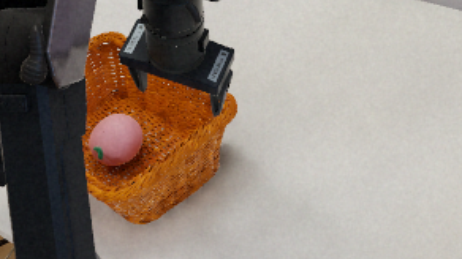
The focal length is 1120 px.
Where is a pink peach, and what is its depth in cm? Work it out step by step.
Position in the image: (122, 131)
Edge pixels: (96, 159), (135, 120)
Span in pixels = sqrt((135 - 96)^2 + (159 - 120)^2) = 55 px
True span ≈ 6.5 cm
Depth = focal length * true span / span in pixels = 1120 * 6.5 / 55 = 132.4 cm
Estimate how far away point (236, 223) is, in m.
1.21
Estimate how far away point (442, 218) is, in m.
1.12
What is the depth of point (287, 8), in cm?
153.0
